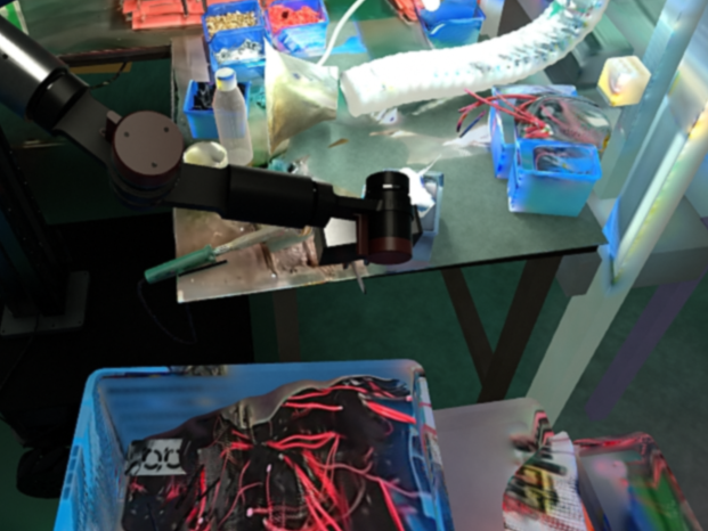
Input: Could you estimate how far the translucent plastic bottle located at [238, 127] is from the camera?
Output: roughly 1159mm
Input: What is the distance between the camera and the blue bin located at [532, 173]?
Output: roughly 1084mm
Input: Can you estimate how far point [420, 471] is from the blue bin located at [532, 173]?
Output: roughly 507mm
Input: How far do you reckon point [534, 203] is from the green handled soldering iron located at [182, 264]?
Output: roughly 596mm
